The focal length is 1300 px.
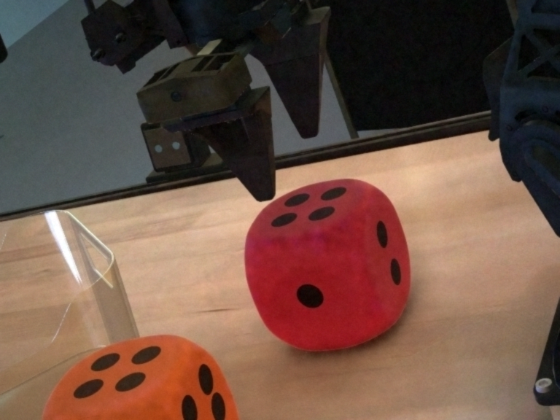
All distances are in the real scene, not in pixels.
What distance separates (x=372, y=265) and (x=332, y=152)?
33.9 cm

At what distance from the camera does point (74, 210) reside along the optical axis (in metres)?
1.19

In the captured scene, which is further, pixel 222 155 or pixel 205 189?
pixel 205 189

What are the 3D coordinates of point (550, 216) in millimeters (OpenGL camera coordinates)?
(128, -3, -615)

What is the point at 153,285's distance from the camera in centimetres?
97.8

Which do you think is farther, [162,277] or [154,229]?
[154,229]

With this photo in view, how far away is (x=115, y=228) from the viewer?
1112mm

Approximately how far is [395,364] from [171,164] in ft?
1.47

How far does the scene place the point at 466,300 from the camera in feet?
2.61

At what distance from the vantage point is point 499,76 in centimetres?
61.0

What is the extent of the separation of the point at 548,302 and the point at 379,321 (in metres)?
0.10

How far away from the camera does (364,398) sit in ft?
2.42

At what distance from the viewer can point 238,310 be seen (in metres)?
0.89

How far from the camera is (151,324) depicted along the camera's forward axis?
3.011 ft

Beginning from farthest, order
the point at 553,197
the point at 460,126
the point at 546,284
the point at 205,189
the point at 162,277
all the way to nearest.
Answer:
the point at 205,189
the point at 460,126
the point at 162,277
the point at 546,284
the point at 553,197

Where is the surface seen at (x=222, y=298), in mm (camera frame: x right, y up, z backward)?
(-40, -63, -916)

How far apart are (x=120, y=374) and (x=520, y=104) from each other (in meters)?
0.25

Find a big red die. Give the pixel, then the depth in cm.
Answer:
(319, 252), 75.9 cm
